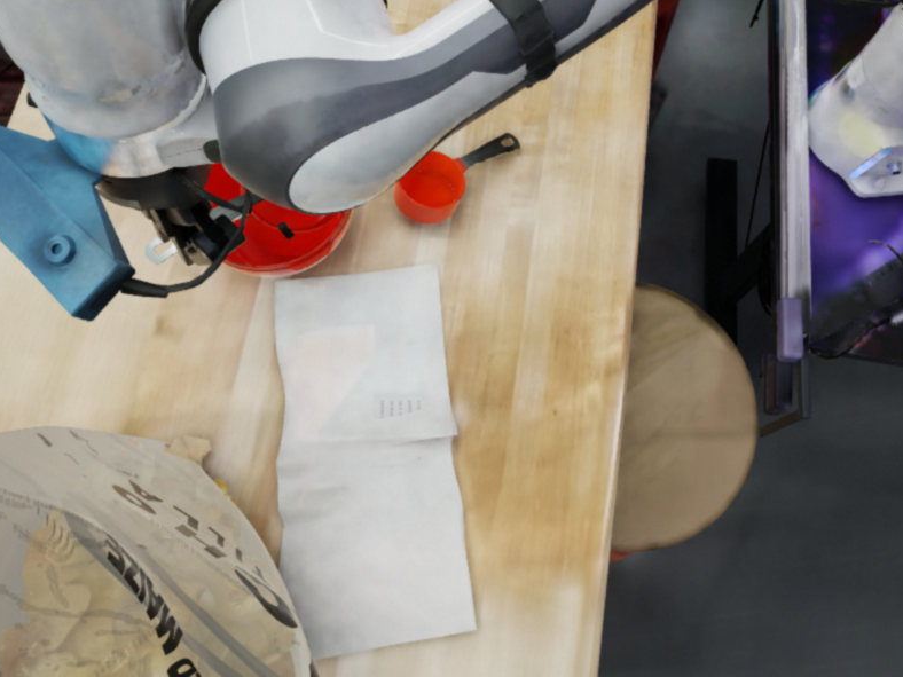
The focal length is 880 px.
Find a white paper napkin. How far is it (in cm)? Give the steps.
Position in the image: (382, 580)
Opposite edges: (345, 275), (382, 647)
Size in pixels = √((382 - 345)² + (647 - 275)²) = 374 px
True size ≈ 30.8 cm
Depth = focal length × true size / size in pixels = 880 × 30.8 / 374 = 72.5 cm
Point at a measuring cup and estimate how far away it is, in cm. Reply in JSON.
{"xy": [424, 194], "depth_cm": 82.7}
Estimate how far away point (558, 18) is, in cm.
41.1
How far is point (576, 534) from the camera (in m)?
0.744
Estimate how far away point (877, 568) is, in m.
1.701
